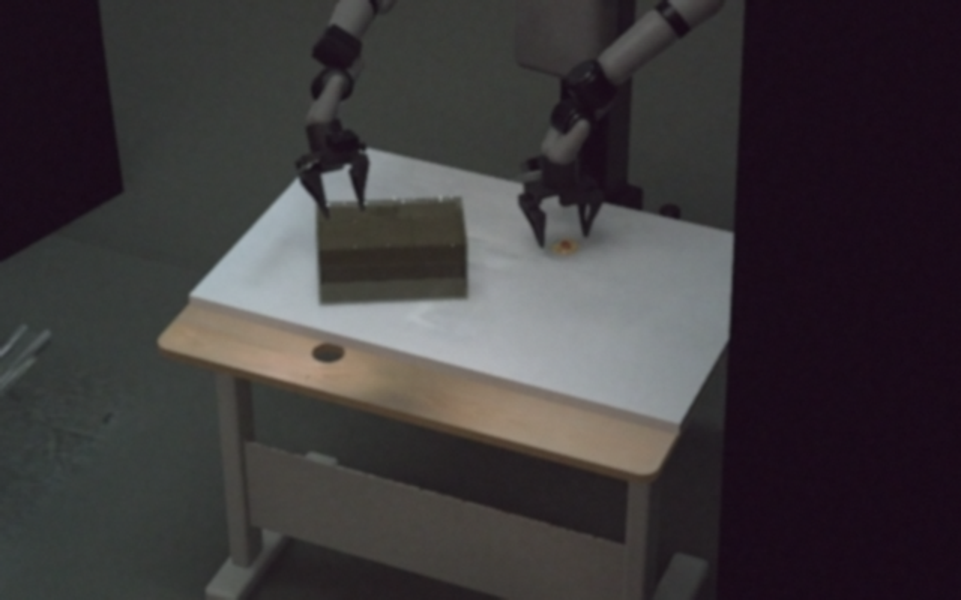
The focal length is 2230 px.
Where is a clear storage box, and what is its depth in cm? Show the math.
Position in the image: (356, 258)
Opposite edges: (316, 254), (468, 247)
Apparent size = sqrt((468 - 316)^2 + (254 - 247)^2) = 152 px
Real size: about 22.8 cm
Depth = focal length * real size / apparent size = 2230 * 22.8 / 152 = 334.5 cm
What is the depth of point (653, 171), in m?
4.802
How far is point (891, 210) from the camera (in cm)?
180.7
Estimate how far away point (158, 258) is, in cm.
453.0
